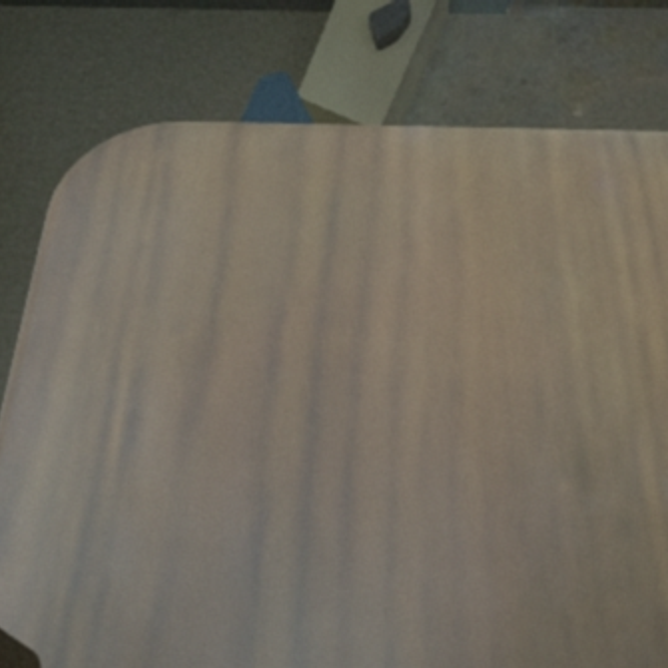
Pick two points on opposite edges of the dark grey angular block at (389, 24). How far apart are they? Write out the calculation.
True span ≈ 6.2 cm
Edge pixels: (369, 24), (408, 24)
Span in pixels = 408 - 369 = 39 px
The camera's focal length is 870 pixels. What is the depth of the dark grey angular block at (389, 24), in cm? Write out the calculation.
Distance from the camera = focal length · true span / span in pixels = 870 · 6.2 / 39 = 138.3 cm
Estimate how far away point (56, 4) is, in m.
1.48
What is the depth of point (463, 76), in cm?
147.1
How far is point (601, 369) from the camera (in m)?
0.20
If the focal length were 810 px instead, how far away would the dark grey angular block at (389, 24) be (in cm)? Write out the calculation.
Distance from the camera = focal length · true span / span in pixels = 810 · 6.2 / 39 = 128.8 cm
